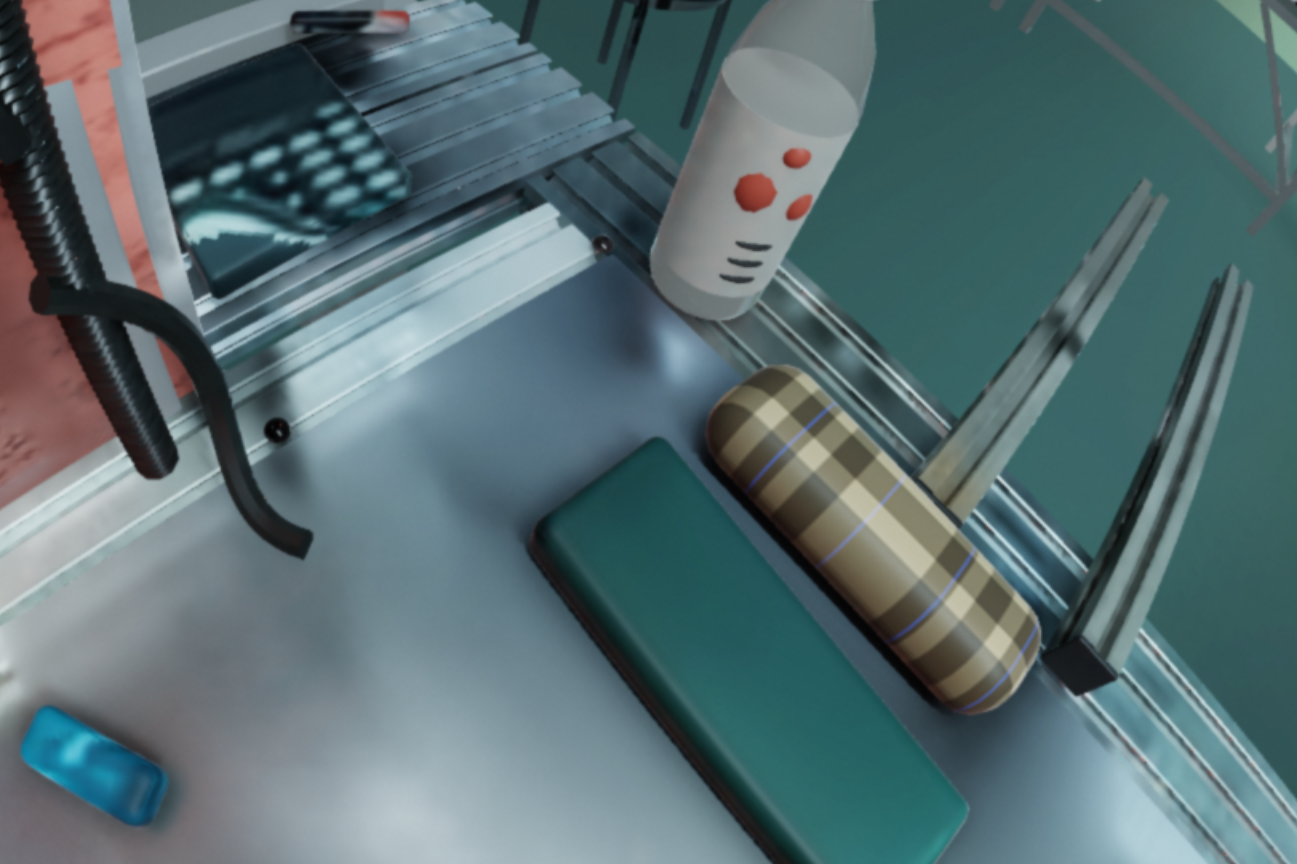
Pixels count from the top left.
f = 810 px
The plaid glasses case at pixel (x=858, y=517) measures 53 millimetres across.
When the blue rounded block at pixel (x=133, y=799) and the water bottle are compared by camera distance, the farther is the water bottle.
